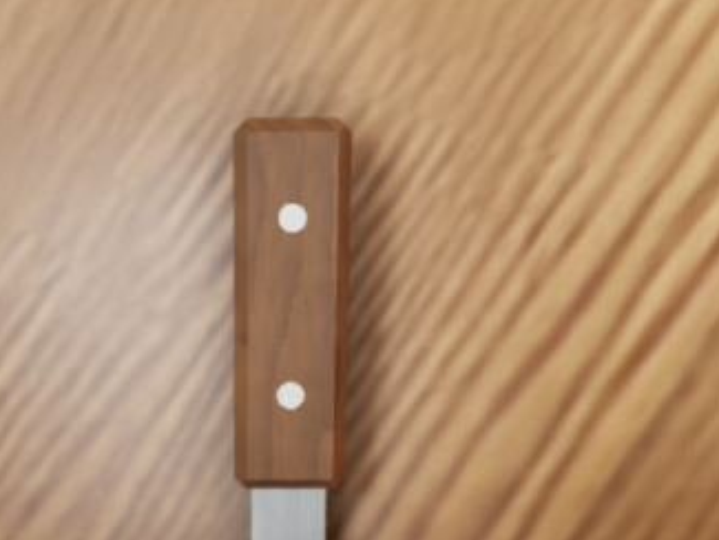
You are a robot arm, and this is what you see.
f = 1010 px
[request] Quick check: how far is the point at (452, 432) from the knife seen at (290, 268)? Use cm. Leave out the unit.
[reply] 4
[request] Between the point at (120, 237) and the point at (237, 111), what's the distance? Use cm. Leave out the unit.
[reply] 3
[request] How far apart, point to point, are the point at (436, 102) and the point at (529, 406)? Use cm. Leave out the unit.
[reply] 5
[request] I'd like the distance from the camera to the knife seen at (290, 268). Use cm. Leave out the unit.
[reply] 15
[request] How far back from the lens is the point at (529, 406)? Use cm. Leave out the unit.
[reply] 17
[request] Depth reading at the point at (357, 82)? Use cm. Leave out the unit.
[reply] 16
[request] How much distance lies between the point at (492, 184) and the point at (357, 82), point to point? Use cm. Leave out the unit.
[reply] 3
